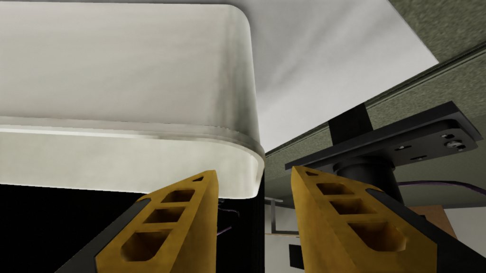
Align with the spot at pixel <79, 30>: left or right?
left
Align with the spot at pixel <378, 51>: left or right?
right
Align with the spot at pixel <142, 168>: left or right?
left
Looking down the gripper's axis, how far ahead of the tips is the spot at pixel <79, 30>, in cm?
3.0 cm
